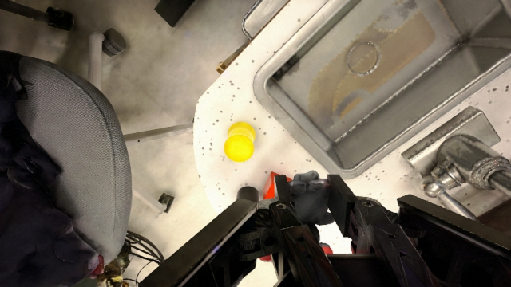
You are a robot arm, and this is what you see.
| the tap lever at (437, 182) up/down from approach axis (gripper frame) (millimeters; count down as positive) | 44 |
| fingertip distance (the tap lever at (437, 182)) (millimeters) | 202 |
